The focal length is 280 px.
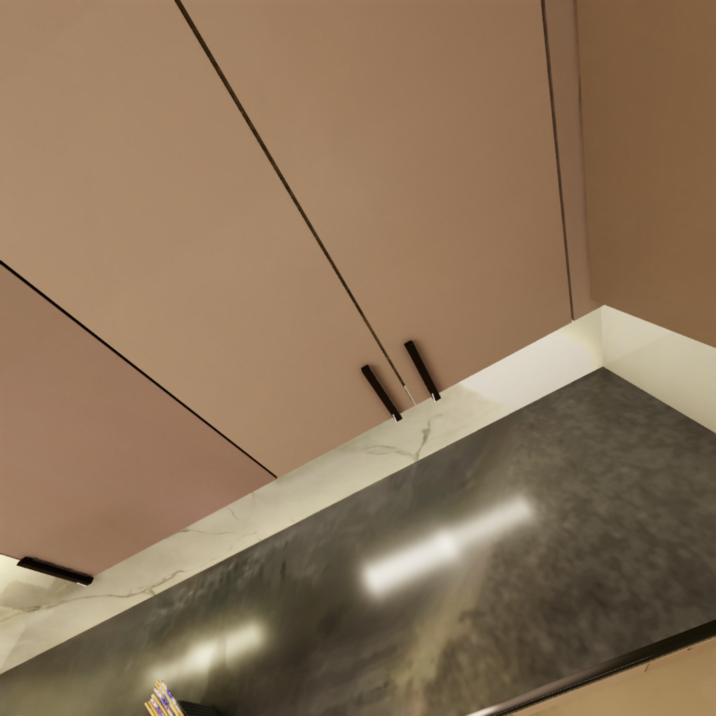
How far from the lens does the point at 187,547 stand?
1040mm

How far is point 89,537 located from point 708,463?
1273 millimetres

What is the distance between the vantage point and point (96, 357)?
320 millimetres

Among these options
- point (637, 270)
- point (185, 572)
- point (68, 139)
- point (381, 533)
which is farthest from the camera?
point (185, 572)

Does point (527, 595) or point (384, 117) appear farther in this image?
point (527, 595)

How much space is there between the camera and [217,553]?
1.094 metres

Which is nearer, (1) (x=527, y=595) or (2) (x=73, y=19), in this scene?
(2) (x=73, y=19)

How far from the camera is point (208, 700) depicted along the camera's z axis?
0.803 metres

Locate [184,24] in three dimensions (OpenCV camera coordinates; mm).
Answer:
(-127, -244, 208)

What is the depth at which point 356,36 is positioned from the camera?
0.227 metres

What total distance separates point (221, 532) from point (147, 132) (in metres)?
1.188

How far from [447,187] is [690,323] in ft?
0.923

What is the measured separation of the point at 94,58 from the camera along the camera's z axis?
0.685 feet

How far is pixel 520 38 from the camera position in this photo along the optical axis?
246mm

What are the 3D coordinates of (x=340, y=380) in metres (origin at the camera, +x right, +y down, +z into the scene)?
(-0.025, 0.031, 0.396)

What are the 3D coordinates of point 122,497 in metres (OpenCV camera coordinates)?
(-0.361, 0.213, 0.436)

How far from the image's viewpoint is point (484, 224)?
0.322 m

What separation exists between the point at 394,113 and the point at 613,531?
0.925m

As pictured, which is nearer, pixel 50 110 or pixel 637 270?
pixel 50 110

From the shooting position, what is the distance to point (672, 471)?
2.238 feet

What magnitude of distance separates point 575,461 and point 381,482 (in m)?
0.597

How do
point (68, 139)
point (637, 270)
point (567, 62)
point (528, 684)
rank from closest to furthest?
1. point (68, 139)
2. point (567, 62)
3. point (637, 270)
4. point (528, 684)

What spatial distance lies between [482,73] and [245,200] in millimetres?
242
